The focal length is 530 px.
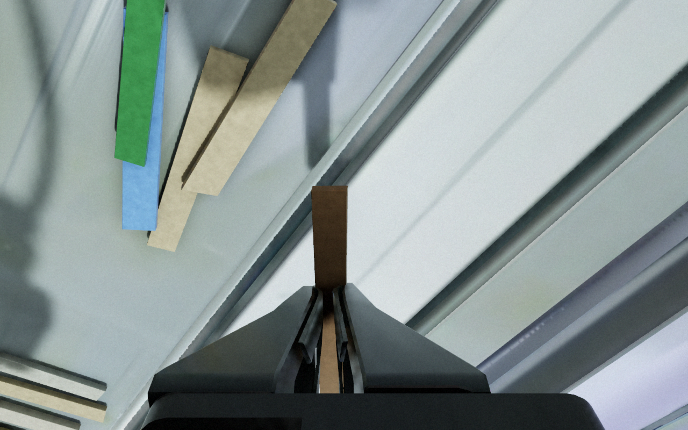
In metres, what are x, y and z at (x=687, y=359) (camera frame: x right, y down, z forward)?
(0.232, 0.098, 0.359)

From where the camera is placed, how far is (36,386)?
274 millimetres

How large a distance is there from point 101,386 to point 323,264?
7.36 inches

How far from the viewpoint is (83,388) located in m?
0.272

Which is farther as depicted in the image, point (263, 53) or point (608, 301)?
point (608, 301)

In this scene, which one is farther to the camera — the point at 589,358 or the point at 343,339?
the point at 589,358

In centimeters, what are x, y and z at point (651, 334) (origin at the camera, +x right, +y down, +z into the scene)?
(13.9, 5.4, 24.0)

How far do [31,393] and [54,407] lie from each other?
0.014 metres

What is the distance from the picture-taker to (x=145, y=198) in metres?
0.202

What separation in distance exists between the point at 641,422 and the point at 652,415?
1.1 centimetres

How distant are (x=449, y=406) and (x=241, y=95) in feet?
0.431

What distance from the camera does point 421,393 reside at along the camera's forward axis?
8.2 centimetres

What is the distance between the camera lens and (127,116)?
0.592 feet

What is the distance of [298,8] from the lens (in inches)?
6.48

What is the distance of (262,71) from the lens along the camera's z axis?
17.5 cm

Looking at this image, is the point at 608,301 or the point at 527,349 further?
the point at 527,349

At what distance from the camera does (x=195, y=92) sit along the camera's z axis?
0.181 metres
